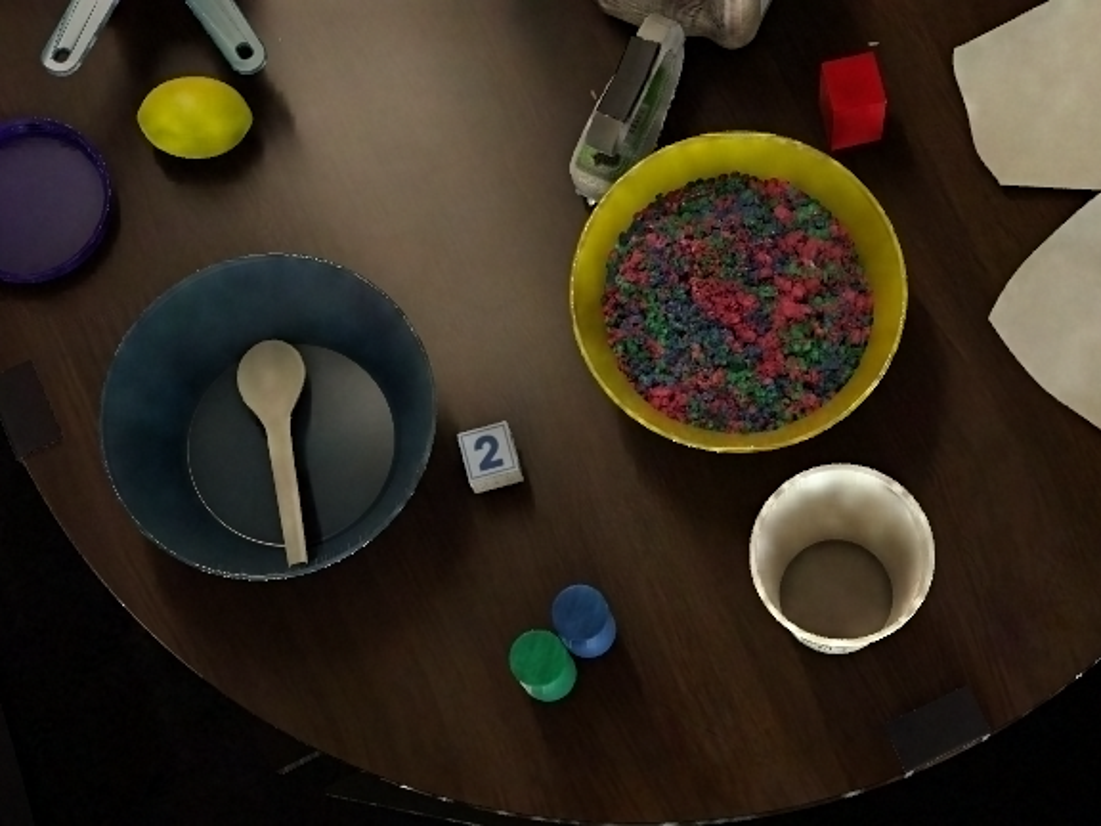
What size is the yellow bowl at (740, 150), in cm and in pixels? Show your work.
Physical size ~ 17.5 cm
Endpoints: (622, 409), (855, 176)
Size in the image = sqrt((855 - 622)**2 + (409 - 176)**2) = 330 px
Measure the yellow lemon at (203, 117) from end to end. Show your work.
Physical size ~ 6.2 cm
Endpoints: (137, 117), (251, 117)
Size in the image = 251 - 137 = 114 px
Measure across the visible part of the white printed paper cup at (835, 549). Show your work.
Physical size ~ 8.9 cm
Endpoints: (776, 489), (907, 621)
Size in the image = sqrt((907 - 776)**2 + (621 - 489)**2) = 186 px
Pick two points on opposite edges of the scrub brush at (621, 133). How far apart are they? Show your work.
Physical size ~ 10.8 cm
Endpoints: (588, 202), (676, 23)
Size in the image = sqrt((676 - 588)**2 + (202 - 23)**2) = 199 px
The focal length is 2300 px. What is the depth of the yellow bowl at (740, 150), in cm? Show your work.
Distance from the camera = focal length * physical size / size in the image = 2300 * 17.5 / 330 = 122.0 cm
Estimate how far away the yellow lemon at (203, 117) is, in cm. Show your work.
Distance from the camera = focal length * physical size / size in the image = 2300 * 6.2 / 114 = 125.1 cm
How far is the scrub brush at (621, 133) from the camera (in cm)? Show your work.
Distance from the camera = focal length * physical size / size in the image = 2300 * 10.8 / 199 = 124.8 cm
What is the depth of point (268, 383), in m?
1.25
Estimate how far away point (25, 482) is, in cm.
236.2
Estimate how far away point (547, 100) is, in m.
1.30
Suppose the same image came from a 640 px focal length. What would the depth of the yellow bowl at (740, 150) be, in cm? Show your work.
Distance from the camera = focal length * physical size / size in the image = 640 * 17.5 / 330 = 33.9 cm
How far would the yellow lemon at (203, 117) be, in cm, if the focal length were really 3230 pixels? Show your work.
Distance from the camera = focal length * physical size / size in the image = 3230 * 6.2 / 114 = 175.7 cm
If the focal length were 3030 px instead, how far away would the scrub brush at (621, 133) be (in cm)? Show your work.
Distance from the camera = focal length * physical size / size in the image = 3030 * 10.8 / 199 = 164.4 cm
